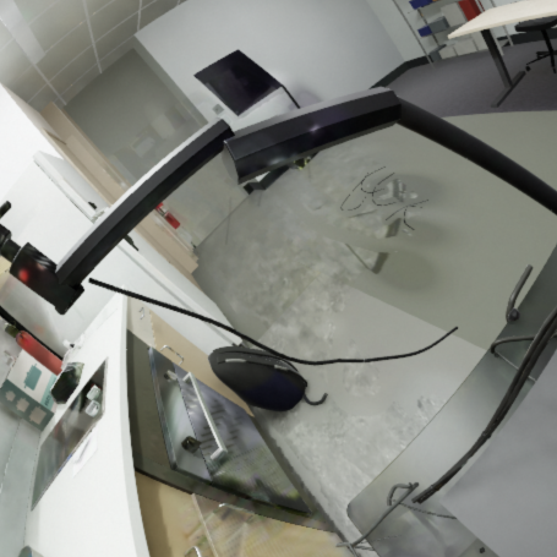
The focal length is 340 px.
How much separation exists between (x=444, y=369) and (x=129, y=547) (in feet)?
3.91

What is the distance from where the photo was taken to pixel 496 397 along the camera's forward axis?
29.7 cm

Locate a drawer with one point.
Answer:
(137, 316)

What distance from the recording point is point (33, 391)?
1044 mm

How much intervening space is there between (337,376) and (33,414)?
133.9 centimetres

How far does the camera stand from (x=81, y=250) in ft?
0.78

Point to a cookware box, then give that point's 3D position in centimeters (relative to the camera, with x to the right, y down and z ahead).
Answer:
(27, 371), at (-101.3, 36.2, 107.8)

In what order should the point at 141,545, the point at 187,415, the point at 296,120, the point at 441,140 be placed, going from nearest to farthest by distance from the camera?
the point at 296,120 < the point at 441,140 < the point at 141,545 < the point at 187,415

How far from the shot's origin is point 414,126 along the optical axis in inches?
12.03

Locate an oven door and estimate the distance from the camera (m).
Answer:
[250, 463], 0.963 m

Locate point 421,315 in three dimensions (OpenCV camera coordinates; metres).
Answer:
(0.641, 0.167, 1.432)

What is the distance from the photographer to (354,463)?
1153mm

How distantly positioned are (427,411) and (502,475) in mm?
1027

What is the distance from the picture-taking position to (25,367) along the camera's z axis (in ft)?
3.54

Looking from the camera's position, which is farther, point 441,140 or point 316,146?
point 441,140

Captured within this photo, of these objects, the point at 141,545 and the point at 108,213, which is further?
the point at 141,545

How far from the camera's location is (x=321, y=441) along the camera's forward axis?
1.33m

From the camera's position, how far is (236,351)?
1512mm

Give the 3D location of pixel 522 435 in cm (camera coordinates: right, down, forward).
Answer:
(20.0, 13.3, 21.1)

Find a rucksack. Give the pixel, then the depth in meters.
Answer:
[241,373], 1.407 meters

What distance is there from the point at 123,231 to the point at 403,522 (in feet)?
1.24
